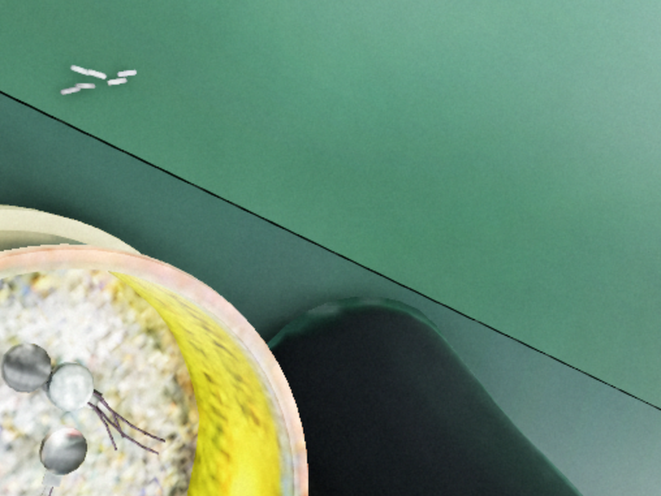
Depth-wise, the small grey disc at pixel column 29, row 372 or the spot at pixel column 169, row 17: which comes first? The small grey disc at pixel column 29, row 372 is the nearer one.
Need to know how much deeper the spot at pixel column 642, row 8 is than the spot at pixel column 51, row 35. That's about 3.7 inches.
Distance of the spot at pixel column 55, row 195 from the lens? 5.9 inches, roughly.
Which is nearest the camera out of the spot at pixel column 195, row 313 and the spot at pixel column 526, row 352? The spot at pixel column 195, row 313, I think.
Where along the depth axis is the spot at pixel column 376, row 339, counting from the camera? Maybe 7.0 inches.
